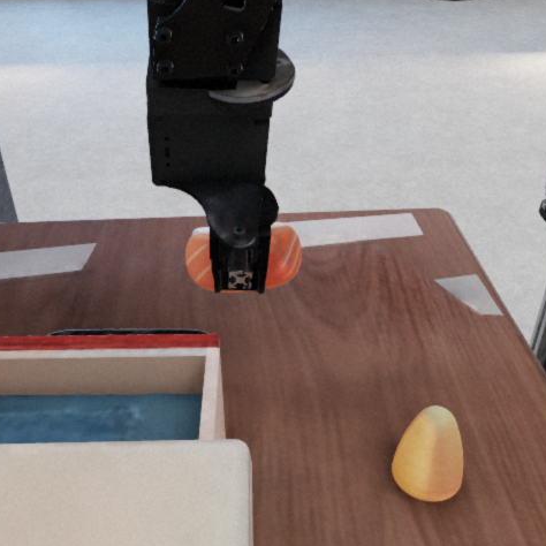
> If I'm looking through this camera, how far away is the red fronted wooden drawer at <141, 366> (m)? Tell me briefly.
The camera is separated from the red fronted wooden drawer at <141, 366> by 0.283m.
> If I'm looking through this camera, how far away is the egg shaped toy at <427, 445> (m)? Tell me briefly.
The camera is separated from the egg shaped toy at <427, 445> by 0.305m.
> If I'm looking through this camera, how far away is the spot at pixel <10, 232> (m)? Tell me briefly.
The camera is separated from the spot at pixel <10, 232> by 0.527m.
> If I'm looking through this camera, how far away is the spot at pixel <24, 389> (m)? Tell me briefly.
The camera is separated from the spot at pixel <24, 389> by 0.289m.
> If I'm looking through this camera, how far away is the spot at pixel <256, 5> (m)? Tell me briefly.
The camera is separated from the spot at pixel <256, 5> by 0.211m.
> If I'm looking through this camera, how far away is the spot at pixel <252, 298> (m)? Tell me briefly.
The camera is separated from the spot at pixel <252, 298> by 0.453m.
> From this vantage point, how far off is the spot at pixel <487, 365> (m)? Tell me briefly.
The range from the camera to the spot at pixel <487, 365> is 0.398m.
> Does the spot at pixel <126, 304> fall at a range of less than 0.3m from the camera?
no
